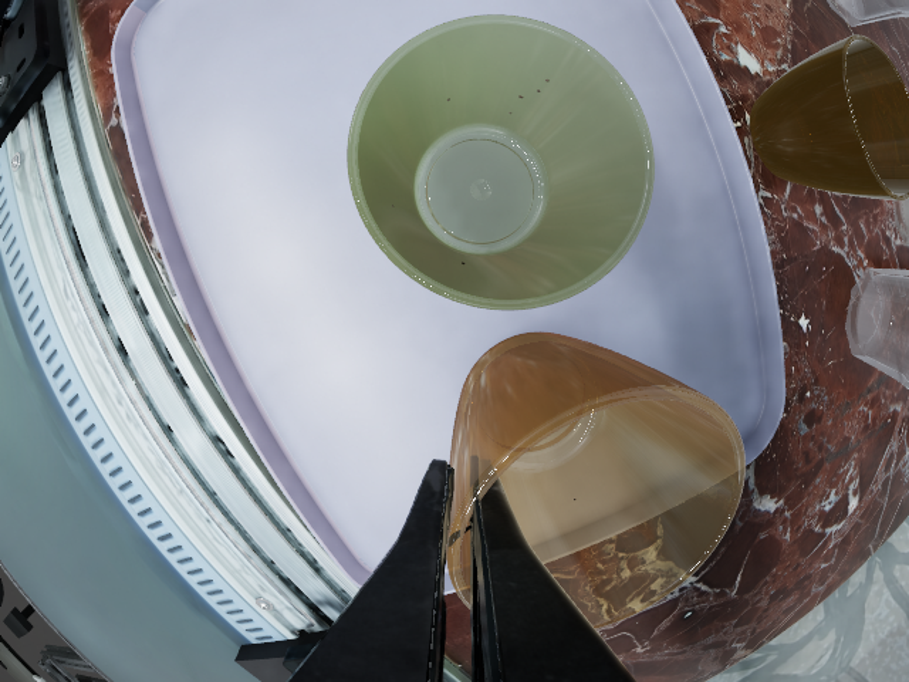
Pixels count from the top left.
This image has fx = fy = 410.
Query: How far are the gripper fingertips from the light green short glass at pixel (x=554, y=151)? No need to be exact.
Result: Around 0.11 m, I'd say.
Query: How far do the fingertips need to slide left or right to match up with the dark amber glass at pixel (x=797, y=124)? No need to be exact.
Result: Estimate: 0.15 m right.
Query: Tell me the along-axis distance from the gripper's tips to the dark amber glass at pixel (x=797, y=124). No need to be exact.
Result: 0.08 m.
